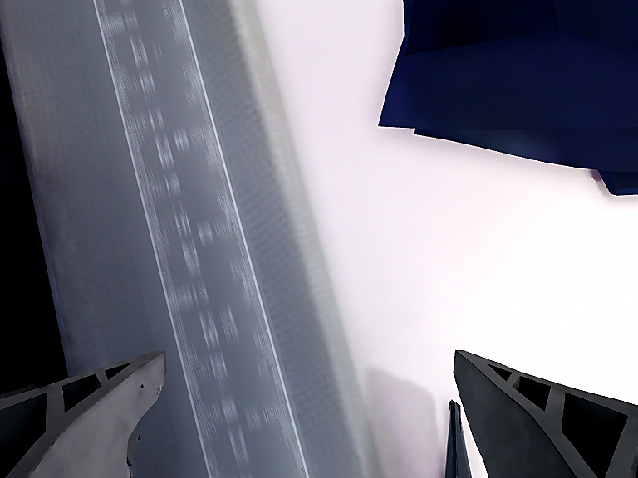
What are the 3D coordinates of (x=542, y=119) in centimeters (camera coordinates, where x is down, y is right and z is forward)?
(-3.2, 5.9, 17.8)

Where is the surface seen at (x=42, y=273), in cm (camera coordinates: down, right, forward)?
(1.7, -13.5, 32.7)

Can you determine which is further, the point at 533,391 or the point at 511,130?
the point at 511,130

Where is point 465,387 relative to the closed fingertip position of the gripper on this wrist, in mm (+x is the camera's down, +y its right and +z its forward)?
(3, 26, -7)

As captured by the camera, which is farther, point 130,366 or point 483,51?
point 483,51

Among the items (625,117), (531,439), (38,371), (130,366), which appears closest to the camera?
(531,439)

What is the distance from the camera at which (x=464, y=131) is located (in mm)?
180

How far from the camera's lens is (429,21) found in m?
0.175

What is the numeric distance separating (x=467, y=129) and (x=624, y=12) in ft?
0.156

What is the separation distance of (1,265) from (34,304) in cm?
2.5

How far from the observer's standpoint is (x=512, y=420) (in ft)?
0.287

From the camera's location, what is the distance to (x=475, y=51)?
181 millimetres

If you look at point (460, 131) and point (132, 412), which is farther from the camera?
point (460, 131)

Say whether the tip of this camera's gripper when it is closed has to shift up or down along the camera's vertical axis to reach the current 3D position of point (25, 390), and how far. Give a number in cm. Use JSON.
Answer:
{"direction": "down", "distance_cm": 15.0}

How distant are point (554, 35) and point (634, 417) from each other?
0.130 meters

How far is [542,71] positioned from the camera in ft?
0.591

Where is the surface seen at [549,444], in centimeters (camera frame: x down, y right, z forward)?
(2.3, 2.6, 7.6)

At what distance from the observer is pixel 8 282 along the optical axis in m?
0.324

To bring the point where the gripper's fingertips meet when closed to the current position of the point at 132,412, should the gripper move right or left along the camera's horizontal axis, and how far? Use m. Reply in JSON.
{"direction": "left", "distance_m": 0.026}

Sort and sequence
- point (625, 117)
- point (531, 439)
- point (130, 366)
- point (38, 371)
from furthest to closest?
point (38, 371)
point (625, 117)
point (130, 366)
point (531, 439)

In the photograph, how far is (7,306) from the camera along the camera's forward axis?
1.061 feet

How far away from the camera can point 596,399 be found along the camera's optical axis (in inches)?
3.44

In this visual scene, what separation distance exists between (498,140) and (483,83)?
0.016 m

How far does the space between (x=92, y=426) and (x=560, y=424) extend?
0.190ft

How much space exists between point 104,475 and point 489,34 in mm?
134

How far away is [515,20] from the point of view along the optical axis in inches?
6.45

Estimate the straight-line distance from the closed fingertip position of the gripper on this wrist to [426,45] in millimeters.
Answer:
97
